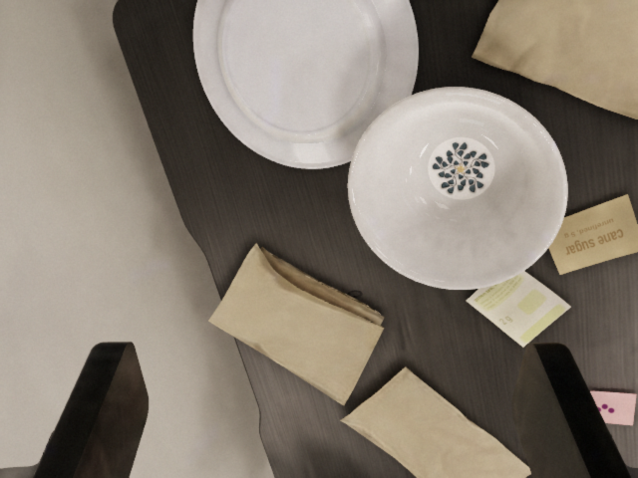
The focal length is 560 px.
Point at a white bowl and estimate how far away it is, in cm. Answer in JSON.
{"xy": [429, 205], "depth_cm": 45.1}
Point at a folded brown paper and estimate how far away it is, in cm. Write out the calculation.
Pixel: (337, 350)
Edge pixels: (232, 282), (366, 362)
Apparent span = sqrt((366 - 232)^2 + (362 - 282)^2) = 156 px
True span: about 15.0 cm
Depth = focal length * true span / apparent span = 560 * 15.0 / 156 = 53.8 cm
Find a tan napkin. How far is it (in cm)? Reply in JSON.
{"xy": [421, 416], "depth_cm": 55.0}
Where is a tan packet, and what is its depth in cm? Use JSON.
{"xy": [588, 241], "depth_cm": 42.4}
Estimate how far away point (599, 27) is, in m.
0.367
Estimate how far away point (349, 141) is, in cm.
45.7
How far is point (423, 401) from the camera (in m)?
0.540
